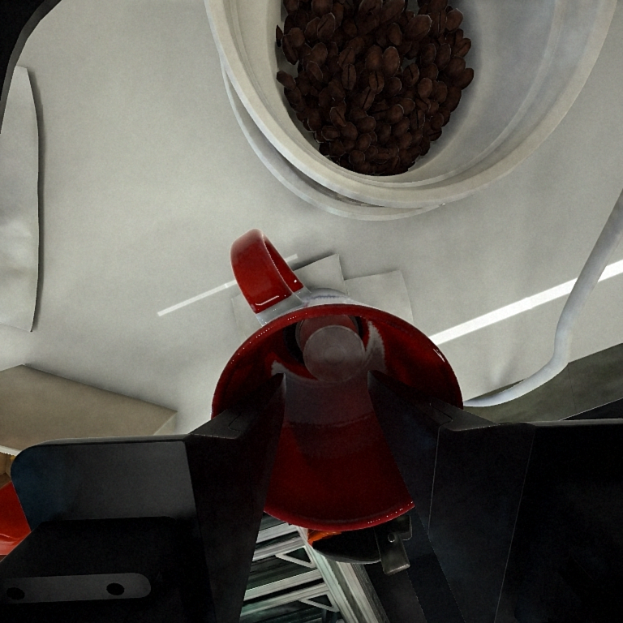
Q: Give the 3D distance separating the white cable located at (593, 271) and the beans located at (369, 159). No need to be exact. Don't use digits.
A: fourteen centimetres
Q: Depth reading at the beans located at (369, 159)? No need to be exact. Don't use digits.
A: twelve centimetres
Q: In three-dimensional space, how far apart are the point at (423, 142) and the point at (52, 100)? No need to be exact. Don't use digits.
A: twenty-five centimetres
Q: Which is closer: the white cable located at (593, 271), the point at (212, 156)?
A: the white cable located at (593, 271)
Q: Which would the camera see as farther away: the point at (521, 159) or the point at (52, 100)?
A: the point at (52, 100)
